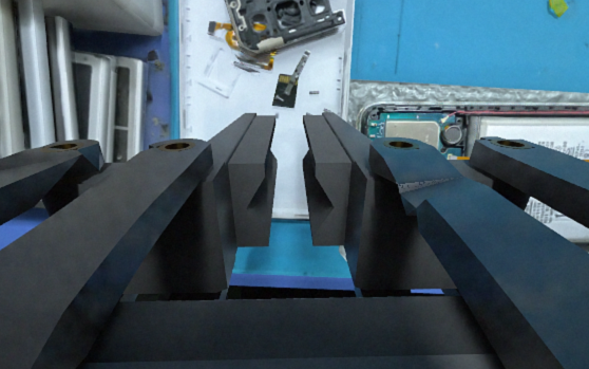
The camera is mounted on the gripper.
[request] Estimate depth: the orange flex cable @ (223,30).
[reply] 5.1 inches
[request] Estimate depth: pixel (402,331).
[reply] 0.8 inches
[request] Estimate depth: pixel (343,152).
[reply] 2.5 inches
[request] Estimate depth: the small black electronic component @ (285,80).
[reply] 5.2 inches
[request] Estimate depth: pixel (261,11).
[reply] 4.8 inches
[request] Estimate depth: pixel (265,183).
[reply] 3.3 inches
